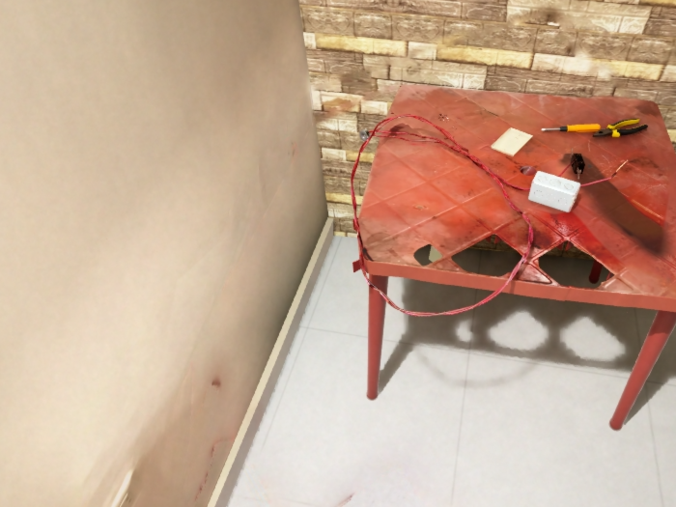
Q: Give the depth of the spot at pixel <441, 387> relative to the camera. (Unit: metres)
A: Approximately 1.74m
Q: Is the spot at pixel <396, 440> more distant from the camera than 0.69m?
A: Yes
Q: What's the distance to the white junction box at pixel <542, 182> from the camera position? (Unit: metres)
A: Approximately 1.21m
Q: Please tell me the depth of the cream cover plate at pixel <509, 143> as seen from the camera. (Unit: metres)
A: Approximately 1.42m
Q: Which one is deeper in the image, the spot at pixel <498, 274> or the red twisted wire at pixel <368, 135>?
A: The spot at pixel <498, 274>
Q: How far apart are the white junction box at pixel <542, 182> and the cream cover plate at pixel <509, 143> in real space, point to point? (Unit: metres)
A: Approximately 0.25m
